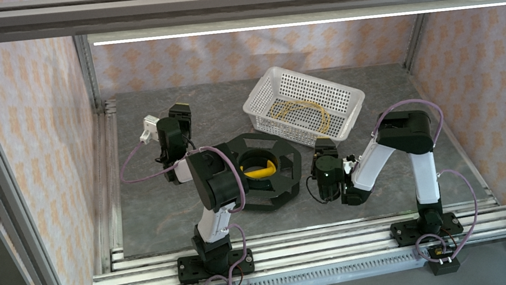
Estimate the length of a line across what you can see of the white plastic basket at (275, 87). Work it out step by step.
Actual size ≈ 35.7 cm
Opposite edges: (249, 93), (354, 123)
Size in pixels = sqrt((354 - 249)^2 + (123 - 93)^2) = 109 px
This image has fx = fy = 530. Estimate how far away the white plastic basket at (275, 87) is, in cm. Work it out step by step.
Depth = focal length * actual size / size in pixels = 530 * 35.7 / 109 = 173.6 cm
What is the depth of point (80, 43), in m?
1.715
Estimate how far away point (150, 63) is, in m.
1.860
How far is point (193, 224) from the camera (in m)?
1.512
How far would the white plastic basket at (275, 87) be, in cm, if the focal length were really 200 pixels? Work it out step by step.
Depth = focal length * actual size / size in pixels = 200 * 35.7 / 109 = 65.5 cm
